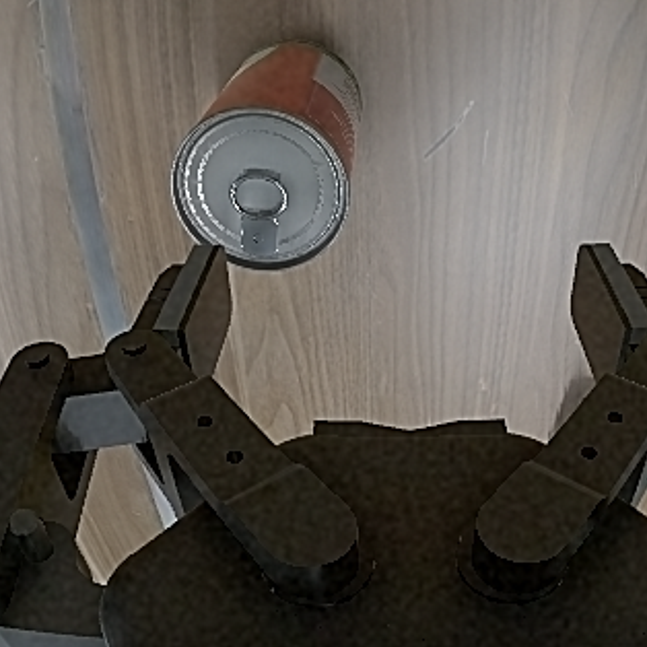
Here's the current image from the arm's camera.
front-most of point (316, 217), point (167, 584): Point (167, 584).
point (534, 141) depth from viewpoint: 12.6 inches.
point (592, 353) depth estimate: 5.8 inches.
point (221, 176) distance from viewpoint: 9.5 inches.
which nearer point (108, 409) vs point (196, 207): Point (108, 409).
line length point (221, 176) to point (592, 353): 5.9 inches.
point (534, 141) → point (196, 207) length: 6.9 inches.
distance point (167, 584) to point (108, 409): 1.9 inches.
